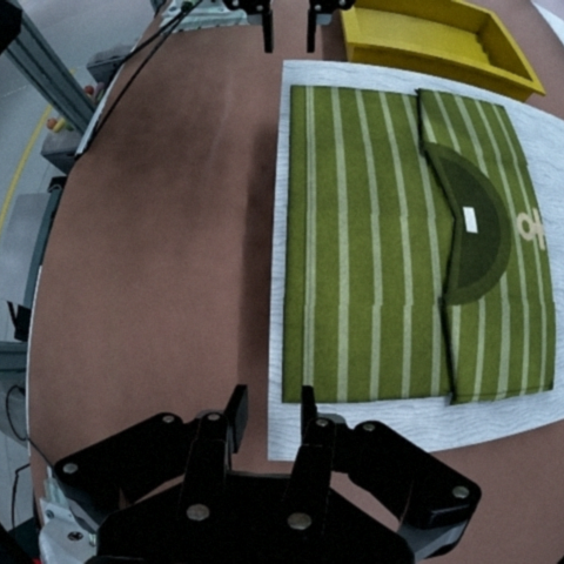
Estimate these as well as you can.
### Which is in closer range of the fingertips, point 381,331 or point 100,168?
point 381,331

### how far forward must the claw go to be level with point 252,463
13 cm

### Tell me the up/down offset of point 252,463 relative to the end effector's line of sight in the wrist image.
15 cm down

### For alignment with point 252,463, would you move the gripper left or right?
left

